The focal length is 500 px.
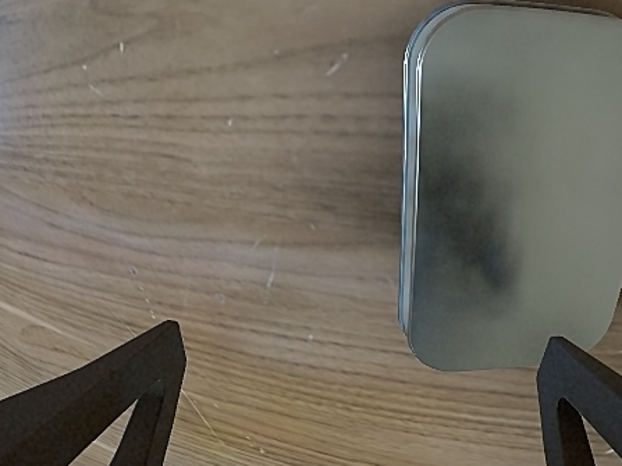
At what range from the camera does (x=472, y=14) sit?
90 millimetres

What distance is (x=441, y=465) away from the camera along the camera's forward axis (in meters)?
0.200

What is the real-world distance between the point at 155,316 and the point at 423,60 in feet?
0.572

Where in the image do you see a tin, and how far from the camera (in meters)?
(479, 198), 0.108 meters

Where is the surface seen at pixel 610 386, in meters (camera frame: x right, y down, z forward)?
(0.053, 0.028, 0.075)

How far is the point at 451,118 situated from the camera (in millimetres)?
100

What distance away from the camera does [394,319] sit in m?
0.174

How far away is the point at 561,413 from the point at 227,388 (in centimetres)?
16.5

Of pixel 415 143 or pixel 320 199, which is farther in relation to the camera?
pixel 320 199

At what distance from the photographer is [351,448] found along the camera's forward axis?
0.704 ft

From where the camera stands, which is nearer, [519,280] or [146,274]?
[519,280]

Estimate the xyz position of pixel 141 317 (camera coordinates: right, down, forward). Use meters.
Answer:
(-0.081, 0.040, 0.226)

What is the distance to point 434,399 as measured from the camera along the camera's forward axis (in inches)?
7.25

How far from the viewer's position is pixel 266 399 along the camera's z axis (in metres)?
0.219

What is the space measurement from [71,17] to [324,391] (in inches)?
7.24

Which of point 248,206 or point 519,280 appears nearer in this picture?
point 519,280

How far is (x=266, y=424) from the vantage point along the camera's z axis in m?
0.228

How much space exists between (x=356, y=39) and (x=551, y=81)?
6.1cm
